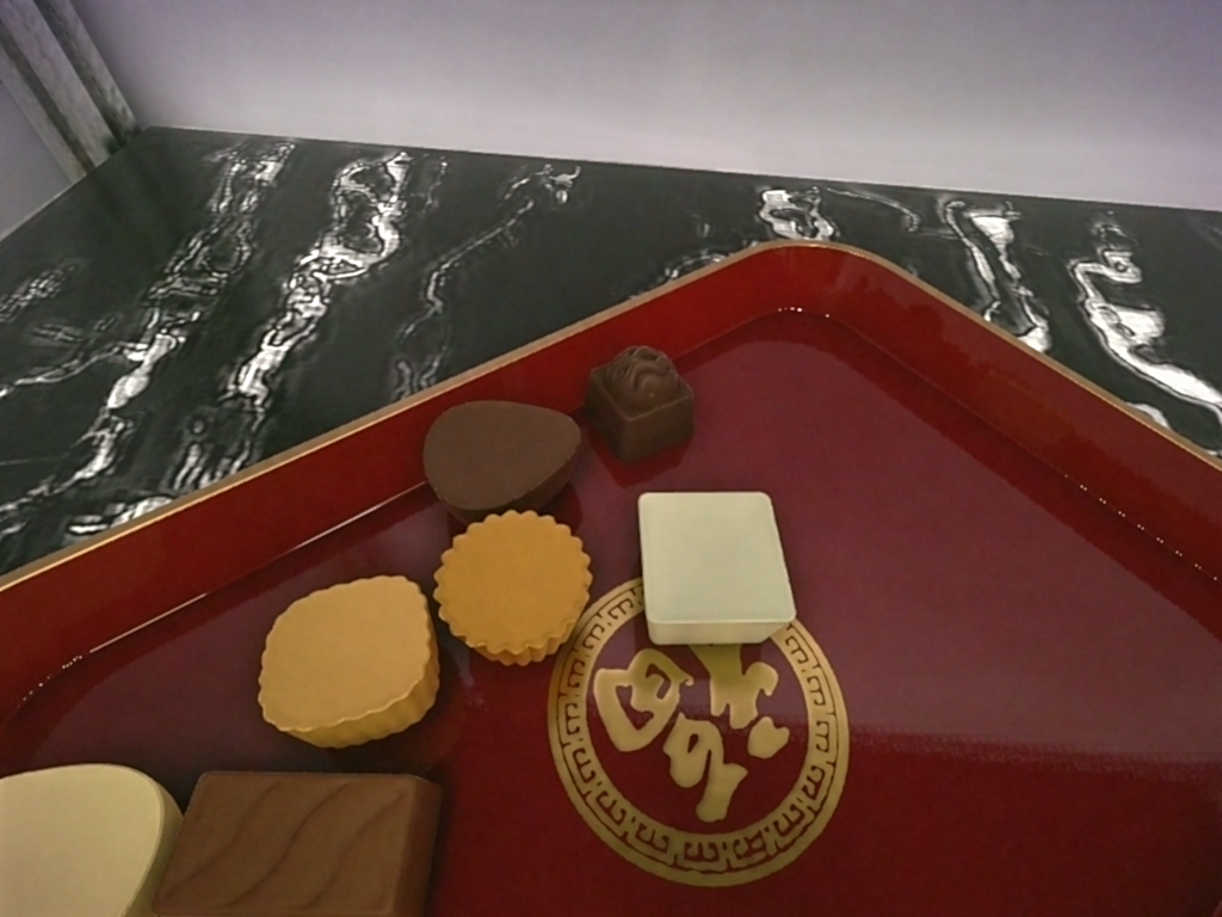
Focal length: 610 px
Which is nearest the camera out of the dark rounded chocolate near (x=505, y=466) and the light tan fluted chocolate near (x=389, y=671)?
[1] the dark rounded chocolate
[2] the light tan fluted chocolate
[2] the light tan fluted chocolate
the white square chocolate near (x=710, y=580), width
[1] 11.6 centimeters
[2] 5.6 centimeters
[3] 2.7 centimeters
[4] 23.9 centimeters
[3] 2.7 centimeters
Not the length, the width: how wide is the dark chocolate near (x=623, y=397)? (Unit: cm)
2.5 centimeters
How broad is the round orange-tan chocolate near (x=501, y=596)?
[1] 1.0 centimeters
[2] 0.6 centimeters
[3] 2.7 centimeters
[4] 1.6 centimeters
[3] 2.7 centimeters
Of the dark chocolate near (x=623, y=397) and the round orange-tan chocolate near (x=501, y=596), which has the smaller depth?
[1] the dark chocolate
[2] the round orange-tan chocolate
[2] the round orange-tan chocolate
